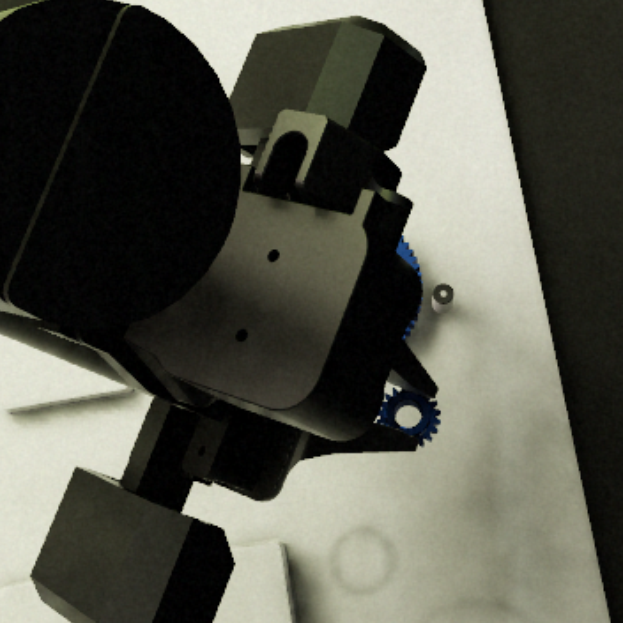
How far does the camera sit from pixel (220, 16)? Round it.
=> About 47cm
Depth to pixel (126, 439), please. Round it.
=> About 44cm
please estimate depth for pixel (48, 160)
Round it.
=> About 19cm
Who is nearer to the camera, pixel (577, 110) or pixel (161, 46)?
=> Pixel (161, 46)
